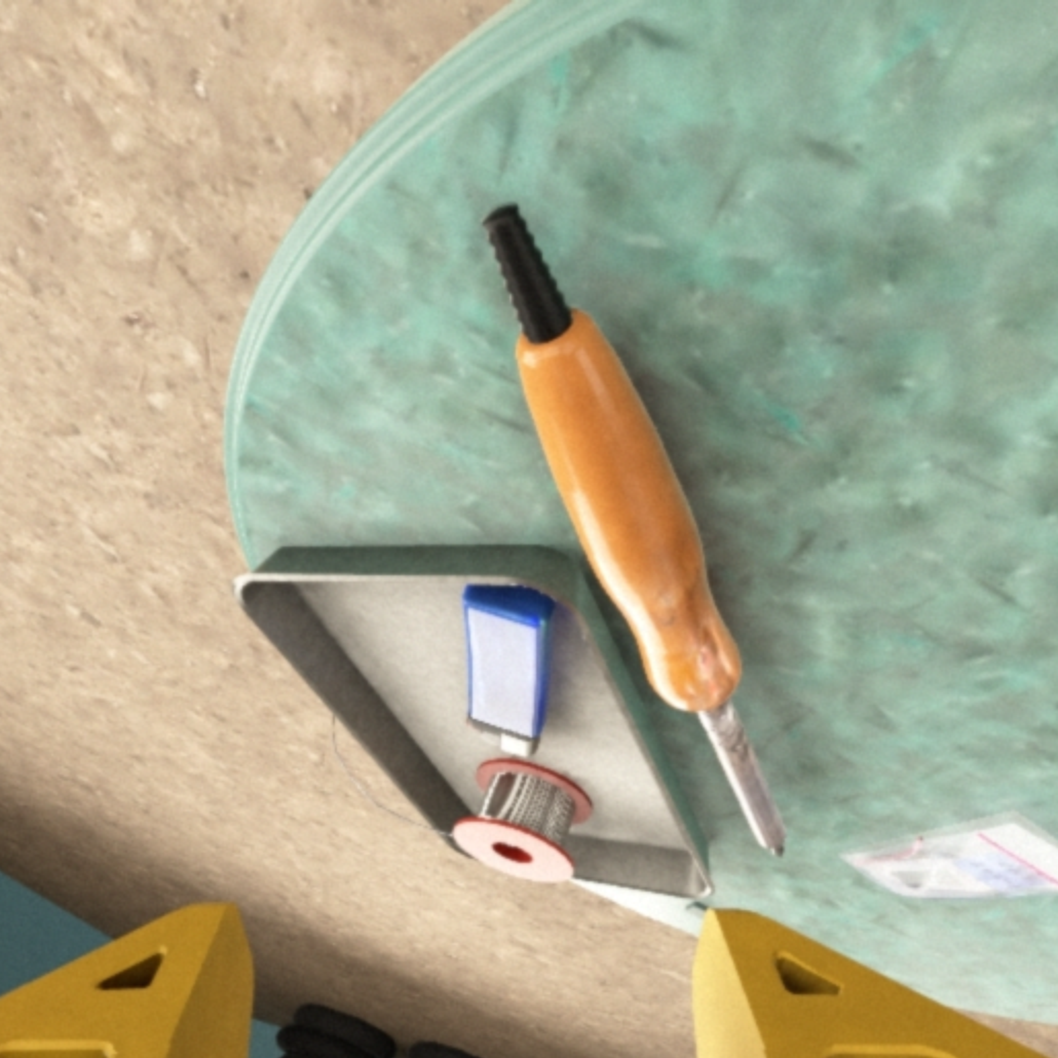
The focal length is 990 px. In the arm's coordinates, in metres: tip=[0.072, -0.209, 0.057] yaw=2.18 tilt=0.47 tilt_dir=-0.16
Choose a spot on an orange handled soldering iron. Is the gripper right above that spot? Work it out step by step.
Orange handled soldering iron: pixel (615, 463)
Where the gripper would land: (730, 222)
Error right in the image ≈ -0.009 m
Error up in the image ≈ -0.041 m
Image right, in the arm's axes = (cos(yaw), sin(yaw)) = (cos(2.18), sin(2.18)) = (-0.572, 0.820)
Image up, in the arm's axes = (-sin(yaw), cos(yaw)) = (-0.820, -0.572)
Move = error right × image right + error up × image up = -0.009 × (-0.572, 0.820) + (-0.041) × (-0.820, -0.572) = (0.039, 0.016) m
Target = tip + move = (0.072, -0.209) + (0.039, 0.016) = (0.111, -0.193) m
Length of the move = √(0.039² + 0.016²) = 0.042 m
Lined up (within 0.02 m)? 0.042 ≥ 0.02, so no
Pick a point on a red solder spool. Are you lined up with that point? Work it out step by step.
Red solder spool: pixel (541, 824)
Where the gripper would land: (730, 222)
Error right in the image ≈ -0.015 m
Error up in the image ≈ -0.227 m
Image right, in the arm's axes = (cos(yaw), sin(yaw)) = (cos(2.18), sin(2.18)) = (-0.572, 0.820)
Image up, in the arm's axes = (-sin(yaw), cos(yaw)) = (-0.820, -0.572)
Move = error right × image right + error up × image up = -0.015 × (-0.572, 0.820) + (-0.227) × (-0.820, -0.572) = (0.195, 0.118) m
Target = tip + move = (0.072, -0.209) + (0.195, 0.118) = (0.267, -0.091) m
Length of the move = √(0.195² + 0.118²) = 0.228 m
Lined up (within 0.02 m)? 0.228 ≥ 0.02, so no
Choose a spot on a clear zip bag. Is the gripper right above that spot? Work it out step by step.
Clear zip bag: pixel (1007, 843)
Where the gripper would land: (730, 222)
Error right in the image ≈ 0.120 m
Error up in the image ≈ -0.171 m
Image right, in the arm's axes = (cos(yaw), sin(yaw)) = (cos(2.18), sin(2.18)) = (-0.572, 0.820)
Image up, in the arm's axes = (-sin(yaw), cos(yaw)) = (-0.820, -0.572)
Move = error right × image right + error up × image up = 0.120 × (-0.572, 0.820) + (-0.171) × (-0.820, -0.572) = (0.072, 0.196) m
Target = tip + move = (0.072, -0.209) + (0.072, 0.196) = (0.144, -0.013) m
Length of the move = √(0.072² + 0.196²) = 0.209 m
Lined up (within 0.02 m)? 0.209 ≥ 0.02, so no
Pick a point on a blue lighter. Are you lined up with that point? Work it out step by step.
Blue lighter: pixel (502, 691)
Where the gripper would land: (730, 222)
Error right in the image ≈ -0.034 m
Error up in the image ≈ -0.157 m
Image right, in the arm's axes = (cos(yaw), sin(yaw)) = (cos(2.18), sin(2.18)) = (-0.572, 0.820)
Image up, in the arm's axes = (-sin(yaw), cos(yaw)) = (-0.820, -0.572)
Move = error right × image right + error up × image up = -0.034 × (-0.572, 0.820) + (-0.157) × (-0.820, -0.572) = (0.148, 0.062) m
Target = tip + move = (0.072, -0.209) + (0.148, 0.062) = (0.220, -0.147) m
Length of the move = √(0.148² + 0.062²) = 0.160 m
Lined up (within 0.02 m)? 0.160 ≥ 0.02, so no
